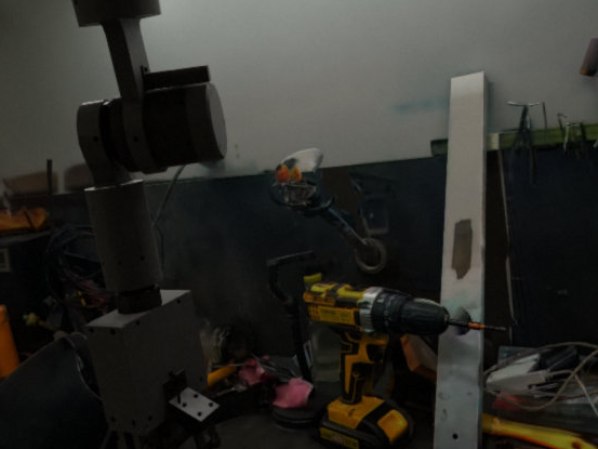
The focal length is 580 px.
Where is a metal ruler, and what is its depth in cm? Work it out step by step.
Pixel: (463, 300)
Edges: (445, 197), (485, 198)
Size in pixels = sqrt((485 - 445)^2 + (198 - 197)^2) = 40 px
Real size: about 4.7 cm
Distance = focal length * real size / size in pixels = 580 * 4.7 / 40 = 68.2 cm
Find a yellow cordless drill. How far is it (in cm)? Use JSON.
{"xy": [370, 432], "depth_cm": 69.9}
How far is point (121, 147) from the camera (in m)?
0.432
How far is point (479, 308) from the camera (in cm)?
67.5
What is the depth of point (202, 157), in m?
0.443
